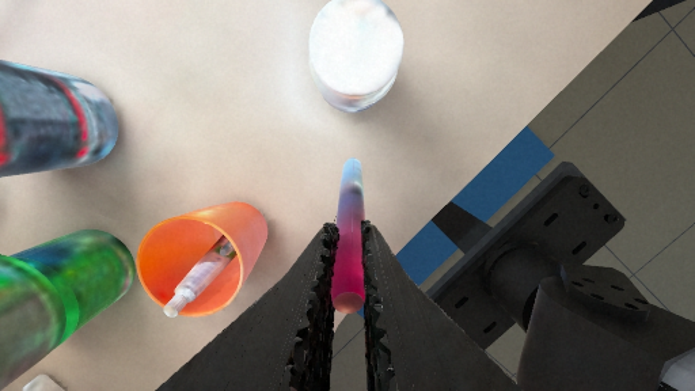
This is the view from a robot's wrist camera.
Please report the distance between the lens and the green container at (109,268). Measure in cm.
about 26.7 centimetres
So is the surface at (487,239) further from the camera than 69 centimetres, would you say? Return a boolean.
false
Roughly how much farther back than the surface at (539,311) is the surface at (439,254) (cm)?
about 89.6 centimetres
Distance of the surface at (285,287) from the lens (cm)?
about 6.0 centimetres
